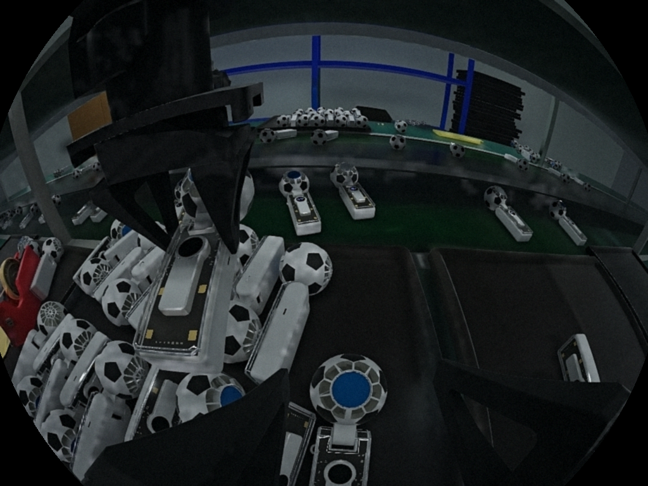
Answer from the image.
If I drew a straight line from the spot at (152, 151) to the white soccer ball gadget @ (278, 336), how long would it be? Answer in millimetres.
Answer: about 174 mm
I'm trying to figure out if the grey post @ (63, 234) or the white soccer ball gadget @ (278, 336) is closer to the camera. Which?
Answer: the white soccer ball gadget
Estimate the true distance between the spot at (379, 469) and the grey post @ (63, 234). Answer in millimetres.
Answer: about 800 mm
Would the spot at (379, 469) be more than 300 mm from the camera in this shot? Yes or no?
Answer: no
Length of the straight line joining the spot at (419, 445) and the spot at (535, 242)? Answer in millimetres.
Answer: about 512 mm
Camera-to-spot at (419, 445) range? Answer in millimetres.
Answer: about 145 mm
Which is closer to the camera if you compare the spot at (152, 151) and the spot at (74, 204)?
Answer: the spot at (152, 151)
